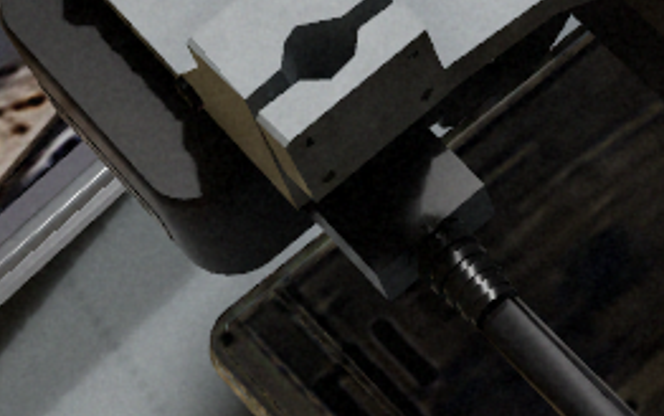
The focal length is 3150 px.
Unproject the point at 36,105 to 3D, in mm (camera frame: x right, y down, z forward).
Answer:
(-49, -17, 524)

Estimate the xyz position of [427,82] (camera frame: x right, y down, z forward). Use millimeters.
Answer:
(10, -13, 337)

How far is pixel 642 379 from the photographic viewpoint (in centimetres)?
46.5

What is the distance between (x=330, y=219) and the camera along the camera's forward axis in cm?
36.0

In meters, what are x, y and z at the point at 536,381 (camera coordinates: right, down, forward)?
(0.023, 0.019, 0.352)

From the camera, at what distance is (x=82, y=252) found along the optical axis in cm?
54.1

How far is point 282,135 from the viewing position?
12.86 inches

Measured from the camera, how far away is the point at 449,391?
0.469 m

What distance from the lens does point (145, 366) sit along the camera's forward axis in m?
0.529

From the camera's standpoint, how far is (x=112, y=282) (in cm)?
53.7

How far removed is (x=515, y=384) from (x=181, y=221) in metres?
0.114

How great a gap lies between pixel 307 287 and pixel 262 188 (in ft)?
0.378

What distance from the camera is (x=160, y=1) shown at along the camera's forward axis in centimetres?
36.4

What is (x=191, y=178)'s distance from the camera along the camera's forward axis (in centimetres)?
36.2
